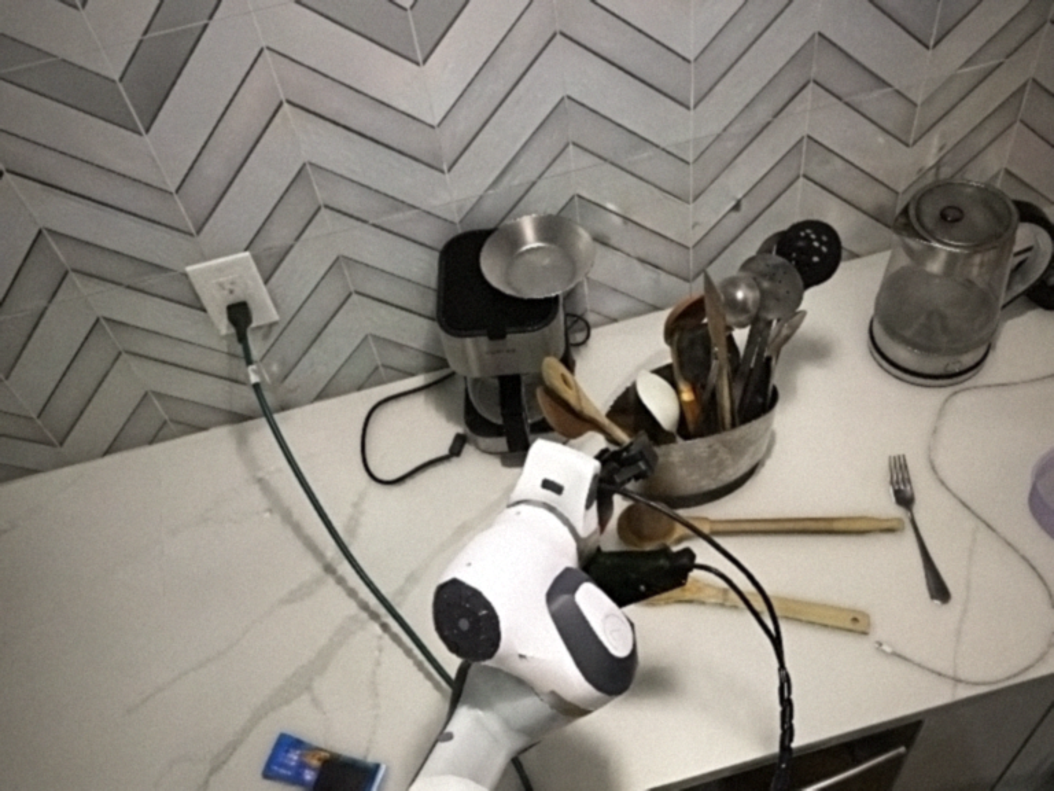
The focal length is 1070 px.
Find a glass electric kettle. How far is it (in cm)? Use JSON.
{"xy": [957, 268], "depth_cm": 124.4}
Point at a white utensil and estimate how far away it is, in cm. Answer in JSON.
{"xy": [656, 400], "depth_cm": 121.0}
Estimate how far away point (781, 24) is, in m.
1.205
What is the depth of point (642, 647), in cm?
123.2
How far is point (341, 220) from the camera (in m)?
1.269
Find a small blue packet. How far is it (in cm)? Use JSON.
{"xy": [320, 776], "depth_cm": 117.4}
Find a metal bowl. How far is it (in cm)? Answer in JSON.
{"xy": [515, 250], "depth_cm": 127.9}
